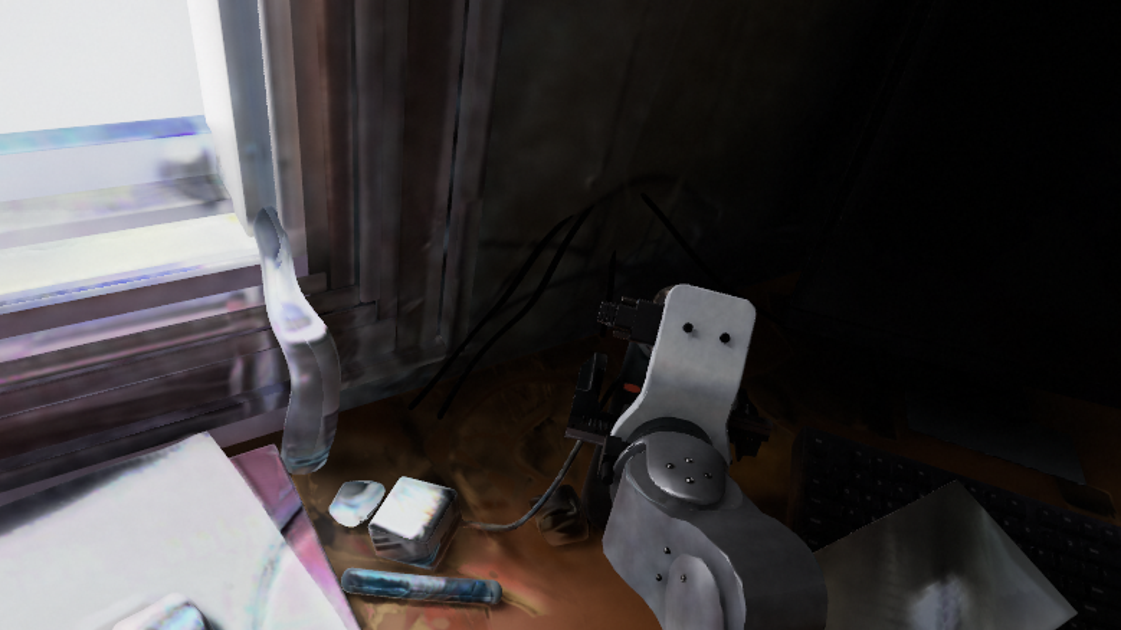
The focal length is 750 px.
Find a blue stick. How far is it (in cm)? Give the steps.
Location: (370, 580)
Edge pixels: (341, 580), (502, 594)
Apparent span = √((502 − 341)² + (594 − 580)²) = 162 px
Physical span ≈ 10.8 cm
Depth = focal length × physical span ÷ apparent span = 750 × 10.8 ÷ 162 = 50.0 cm
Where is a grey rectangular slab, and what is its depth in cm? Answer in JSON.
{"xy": [921, 584], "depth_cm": 47.0}
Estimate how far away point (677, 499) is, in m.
0.326
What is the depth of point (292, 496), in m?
0.523
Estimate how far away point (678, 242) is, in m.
0.701
